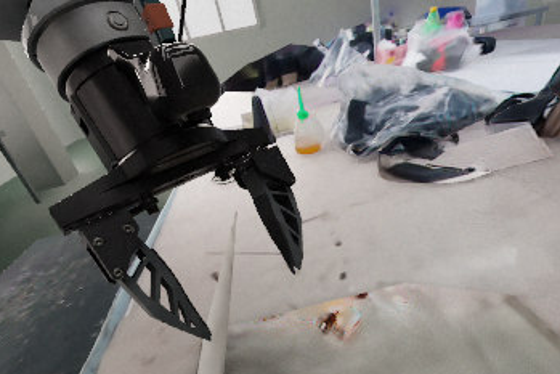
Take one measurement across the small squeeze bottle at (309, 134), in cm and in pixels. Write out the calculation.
Physical size ≈ 9.4 cm
Opposite edges: (309, 112), (309, 153)
Size in pixels = 153 - 112 = 41 px
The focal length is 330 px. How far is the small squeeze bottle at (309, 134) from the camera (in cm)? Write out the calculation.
Distance from the camera = focal length × physical size / size in pixels = 330 × 9.4 / 41 = 75.7 cm
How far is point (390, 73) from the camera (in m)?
0.89
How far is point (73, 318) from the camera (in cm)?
59.5
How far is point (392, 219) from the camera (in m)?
0.48
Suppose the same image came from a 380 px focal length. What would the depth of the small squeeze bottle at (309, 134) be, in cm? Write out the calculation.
Distance from the camera = focal length × physical size / size in pixels = 380 × 9.4 / 41 = 87.1 cm
